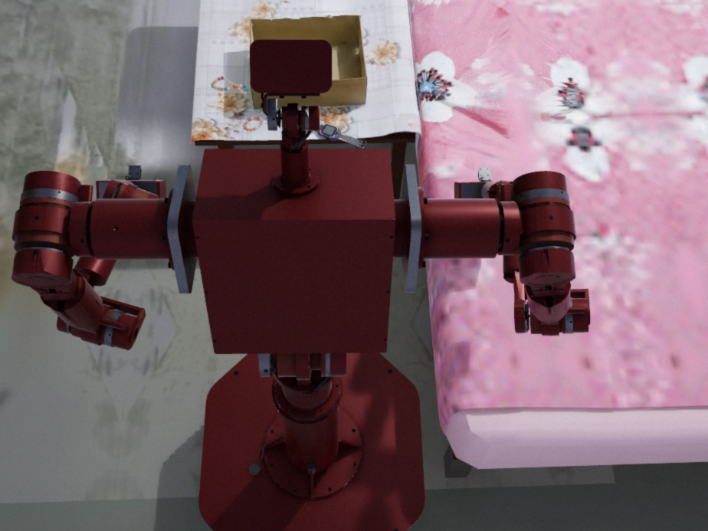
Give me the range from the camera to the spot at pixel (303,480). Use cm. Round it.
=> 205 cm
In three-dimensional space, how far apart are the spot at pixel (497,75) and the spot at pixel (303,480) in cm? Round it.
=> 124 cm
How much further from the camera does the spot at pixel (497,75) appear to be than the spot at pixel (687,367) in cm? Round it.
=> 37 cm
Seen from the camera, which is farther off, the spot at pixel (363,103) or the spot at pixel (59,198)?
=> the spot at pixel (363,103)
